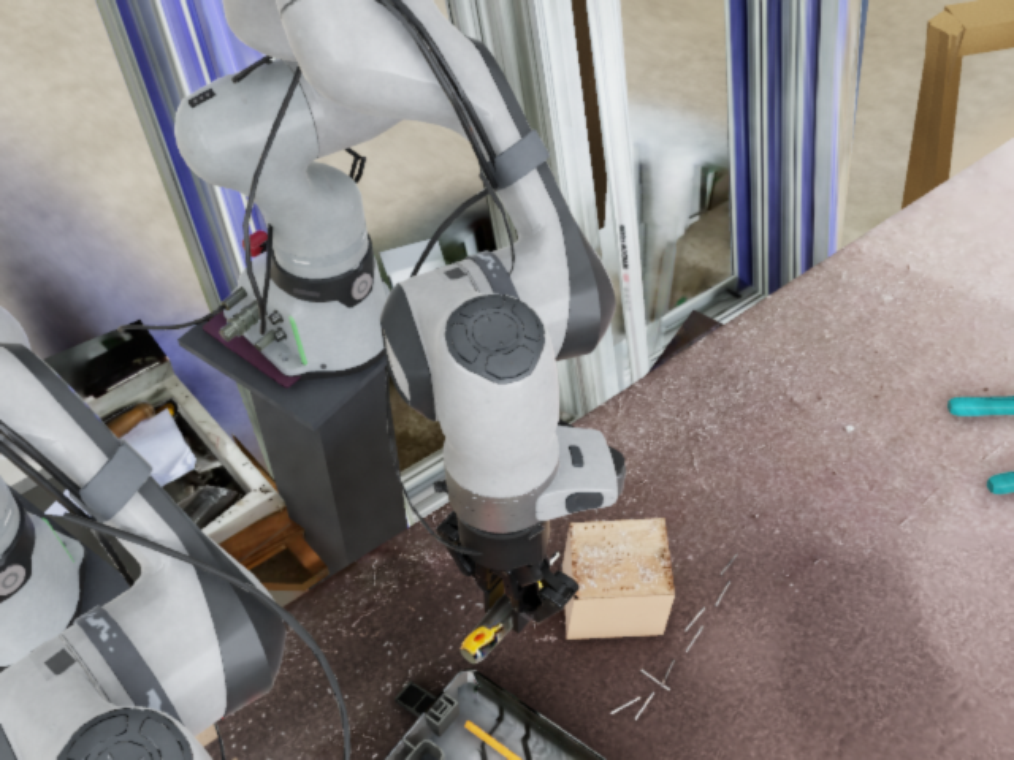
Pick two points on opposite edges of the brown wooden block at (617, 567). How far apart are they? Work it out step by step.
Physical span ≈ 11.8 cm
Edges: (615, 521), (621, 636)
Span in pixels = √((621 - 615)² + (636 - 521)²) = 115 px
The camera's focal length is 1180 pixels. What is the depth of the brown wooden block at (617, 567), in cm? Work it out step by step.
Depth = focal length · physical span / span in pixels = 1180 · 11.8 / 115 = 121.1 cm
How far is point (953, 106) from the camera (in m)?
2.325
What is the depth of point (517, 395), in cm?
79.5
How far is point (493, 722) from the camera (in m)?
1.152
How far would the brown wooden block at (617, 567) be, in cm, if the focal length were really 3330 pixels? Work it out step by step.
Depth = focal length · physical span / span in pixels = 3330 · 11.8 / 115 = 341.7 cm
